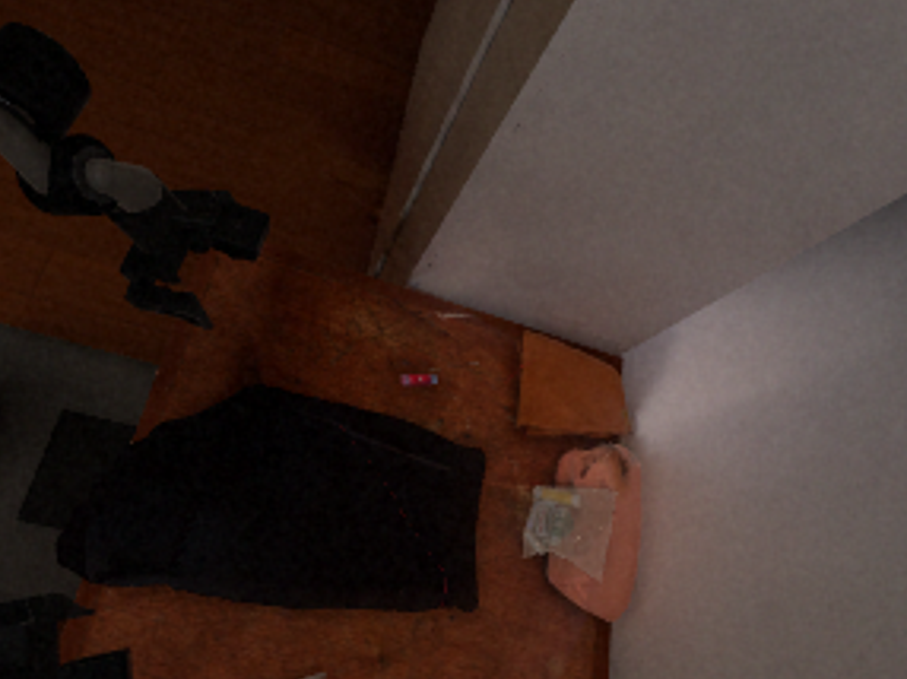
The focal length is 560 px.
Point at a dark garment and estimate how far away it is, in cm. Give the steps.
Pixel: (248, 468)
Opposite edges: (95, 474), (475, 521)
Apparent size = sqrt((475 - 95)^2 + (521 - 474)^2) = 383 px
Physical size: about 46.6 cm
Distance = focal length * physical size / apparent size = 560 * 46.6 / 383 = 68.1 cm
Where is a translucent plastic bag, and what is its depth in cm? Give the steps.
Pixel: (581, 518)
Opposite edges: (526, 521), (608, 537)
Apparent size = sqrt((608 - 526)^2 + (537 - 521)^2) = 84 px
Physical size: about 10.3 cm
Distance = focal length * physical size / apparent size = 560 * 10.3 / 84 = 68.7 cm
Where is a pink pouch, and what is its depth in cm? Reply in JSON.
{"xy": [578, 474], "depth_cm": 74.4}
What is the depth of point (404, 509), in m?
0.713
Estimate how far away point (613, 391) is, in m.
0.815
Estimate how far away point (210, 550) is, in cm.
64.0
